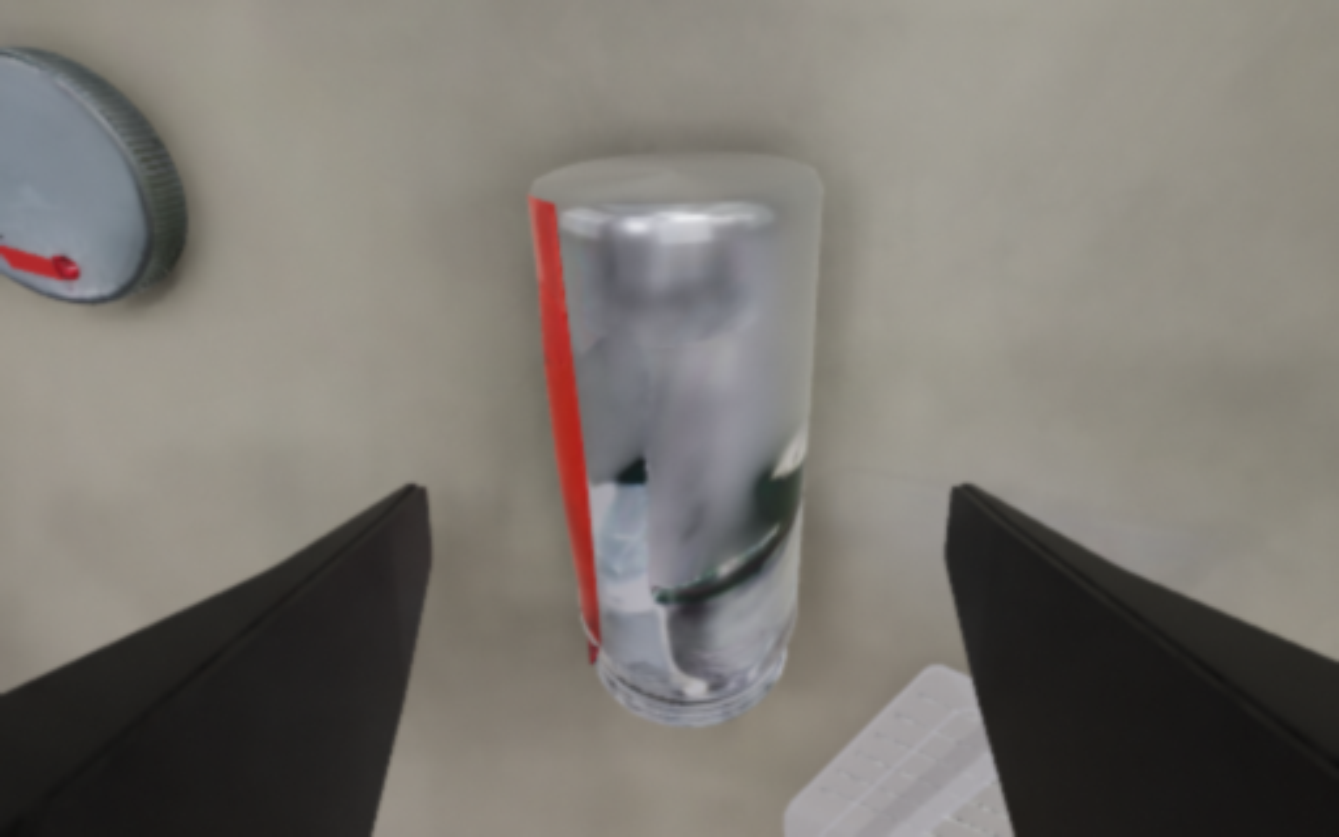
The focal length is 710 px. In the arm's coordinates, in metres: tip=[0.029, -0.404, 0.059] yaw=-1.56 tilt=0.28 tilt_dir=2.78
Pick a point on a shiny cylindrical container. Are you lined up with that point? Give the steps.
Shiny cylindrical container: pixel (660, 265)
Where the gripper would land: (699, 443)
Gap right in the picture ≈ -0.006 m
Gap up in the picture ≈ 0.033 m
Picture right, in the arm's axes = (cos(yaw), sin(yaw)) = (cos(-1.56), sin(-1.56)) = (0.011, -1.000)
Picture up, in the arm's axes = (-sin(yaw), cos(yaw)) = (1.000, 0.011)
Move = gap right × picture right + gap up × picture up = -0.006 × (0.011, -1.000) + 0.033 × (1.000, 0.011) = (0.033, 0.006) m
Goal = tip + move = (0.029, -0.404) + (0.033, 0.006) = (0.062, -0.398) m
Distance to move = √(0.033² + 0.006²) = 0.034 m
Lined up (within 0.02 m)? 0.034 ≥ 0.02, so no
